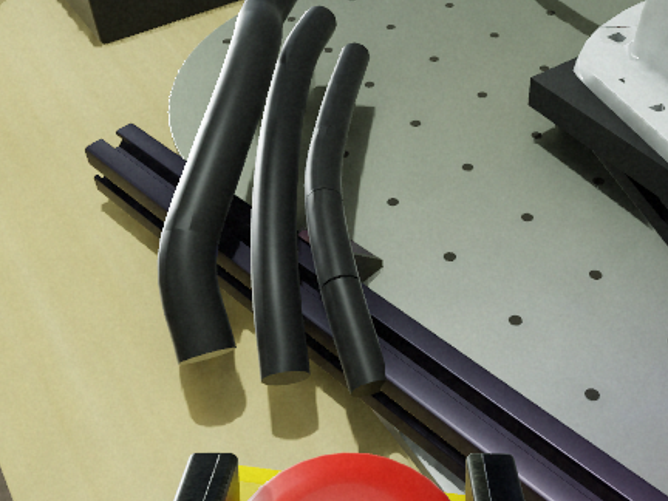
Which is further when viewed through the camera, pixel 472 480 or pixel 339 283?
pixel 339 283

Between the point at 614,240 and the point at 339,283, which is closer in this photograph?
the point at 339,283

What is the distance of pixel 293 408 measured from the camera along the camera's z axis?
303mm

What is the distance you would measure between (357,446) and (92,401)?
0.097 meters

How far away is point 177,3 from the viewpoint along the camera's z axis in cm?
49.1

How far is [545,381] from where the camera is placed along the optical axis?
0.970ft

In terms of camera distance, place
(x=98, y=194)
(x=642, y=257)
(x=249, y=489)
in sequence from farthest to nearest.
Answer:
(x=98, y=194), (x=642, y=257), (x=249, y=489)

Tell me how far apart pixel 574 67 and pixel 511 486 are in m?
0.282

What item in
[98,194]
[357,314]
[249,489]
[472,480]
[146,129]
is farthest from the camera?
[146,129]

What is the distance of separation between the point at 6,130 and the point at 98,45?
0.271ft

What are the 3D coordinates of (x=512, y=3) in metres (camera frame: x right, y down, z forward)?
(0.102, -0.141, 0.480)

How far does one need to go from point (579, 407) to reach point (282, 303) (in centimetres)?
10.6

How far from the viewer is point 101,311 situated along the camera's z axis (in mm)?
342

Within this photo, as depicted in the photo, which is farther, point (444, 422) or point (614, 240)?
point (614, 240)

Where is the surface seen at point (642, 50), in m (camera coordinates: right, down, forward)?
(0.130, -0.085, 0.354)

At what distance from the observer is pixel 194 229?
293 mm

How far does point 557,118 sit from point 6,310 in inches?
9.47

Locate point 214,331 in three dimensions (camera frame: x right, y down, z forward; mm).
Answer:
(-39, 27, 285)

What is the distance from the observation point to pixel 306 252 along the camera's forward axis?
1.026 feet

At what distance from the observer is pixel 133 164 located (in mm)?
356

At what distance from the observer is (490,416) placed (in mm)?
267

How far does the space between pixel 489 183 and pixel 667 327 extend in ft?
0.330

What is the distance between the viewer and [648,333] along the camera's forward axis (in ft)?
1.008
